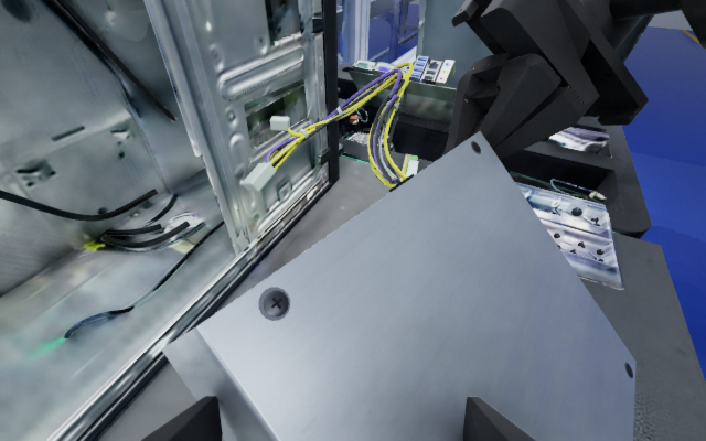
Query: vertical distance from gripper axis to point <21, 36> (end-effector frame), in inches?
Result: up by 5 in
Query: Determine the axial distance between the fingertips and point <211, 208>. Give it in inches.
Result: 10 in
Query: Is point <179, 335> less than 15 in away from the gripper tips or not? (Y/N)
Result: Y
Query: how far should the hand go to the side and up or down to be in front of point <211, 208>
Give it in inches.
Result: left by 6 in / up by 0 in
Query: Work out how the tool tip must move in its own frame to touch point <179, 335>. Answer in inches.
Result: left by 5 in / down by 3 in / forward by 5 in
